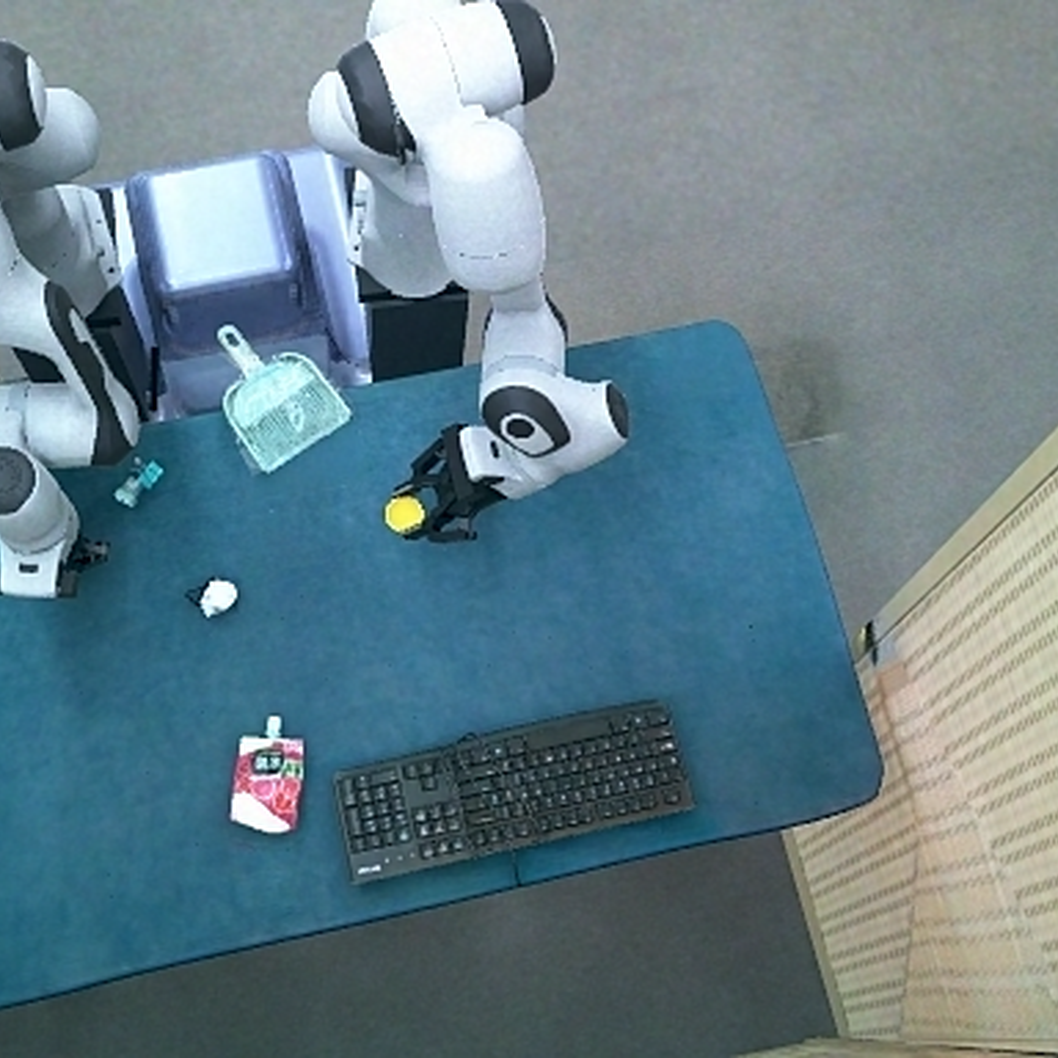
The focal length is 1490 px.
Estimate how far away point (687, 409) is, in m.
2.064
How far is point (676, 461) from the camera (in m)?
2.039
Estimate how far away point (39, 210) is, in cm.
182.8
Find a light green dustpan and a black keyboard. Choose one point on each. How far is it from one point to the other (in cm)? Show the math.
Light green dustpan: at (268, 398), depth ~ 201.4 cm
Black keyboard: at (640, 739), depth ~ 190.9 cm
Gap in the image plane ~ 66.6 cm
Depth gap = 201.4 - 190.9 = 10.5 cm
Distance = sqrt(gap in the image plane**2 + depth gap**2) = sqrt(66.6**2 + 10.5**2) = 67.4 cm
